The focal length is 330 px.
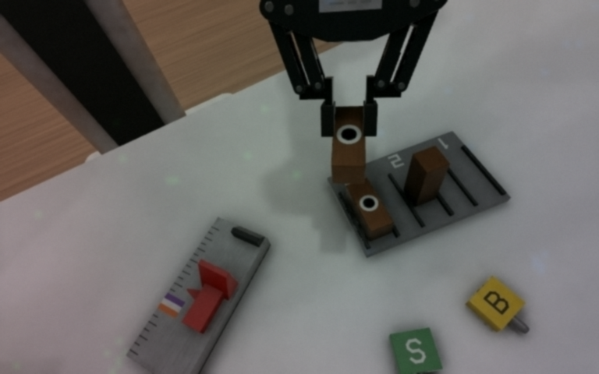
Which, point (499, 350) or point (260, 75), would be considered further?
point (260, 75)

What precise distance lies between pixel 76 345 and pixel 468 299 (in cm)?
28.6

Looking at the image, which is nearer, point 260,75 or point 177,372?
point 177,372

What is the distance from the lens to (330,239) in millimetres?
269

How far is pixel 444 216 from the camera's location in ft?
0.856

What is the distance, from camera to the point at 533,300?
22.7cm

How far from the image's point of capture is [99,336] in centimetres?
24.9

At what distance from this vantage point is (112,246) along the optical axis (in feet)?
0.952

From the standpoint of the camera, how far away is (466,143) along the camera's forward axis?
0.304 metres

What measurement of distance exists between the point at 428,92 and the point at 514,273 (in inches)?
7.57

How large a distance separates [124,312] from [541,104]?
410 mm

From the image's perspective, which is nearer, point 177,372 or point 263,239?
point 177,372

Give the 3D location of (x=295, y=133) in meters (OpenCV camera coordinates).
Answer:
(-0.004, -0.054, 0.336)

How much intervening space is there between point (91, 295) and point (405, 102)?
0.333 m

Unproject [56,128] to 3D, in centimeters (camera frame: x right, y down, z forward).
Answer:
(-110.5, -26.4, 152.1)

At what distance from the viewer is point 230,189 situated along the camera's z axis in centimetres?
30.8

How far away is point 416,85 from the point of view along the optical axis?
0.352m
